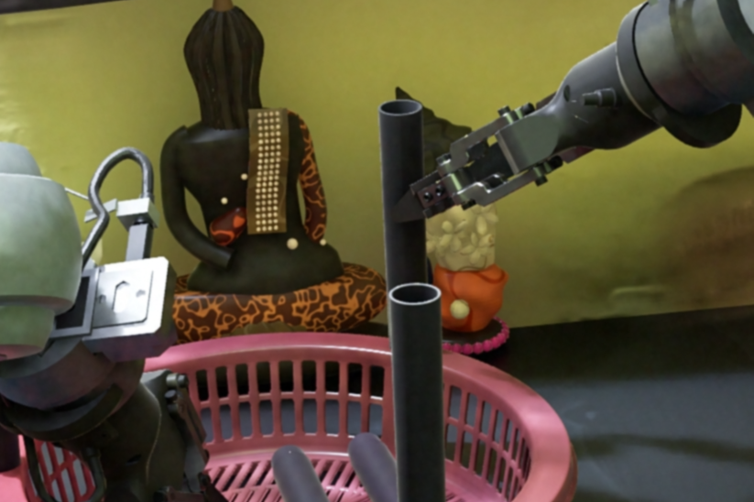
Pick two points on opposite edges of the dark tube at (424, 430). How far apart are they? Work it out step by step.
Physical span: about 2.3 cm
Edges: (394, 432), (444, 429)
Span in pixels = sqrt((444 - 394)^2 + (432 - 429)^2) = 50 px
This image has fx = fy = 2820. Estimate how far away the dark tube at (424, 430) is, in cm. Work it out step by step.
Distance = focal length * physical span / span in pixels = 2820 * 2.3 / 50 = 129.7 cm
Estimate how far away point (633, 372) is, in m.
1.707
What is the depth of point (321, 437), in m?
1.609
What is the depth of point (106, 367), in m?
1.329
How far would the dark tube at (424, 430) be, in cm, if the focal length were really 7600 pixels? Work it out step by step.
Distance = focal length * physical span / span in pixels = 7600 * 2.3 / 50 = 349.6 cm
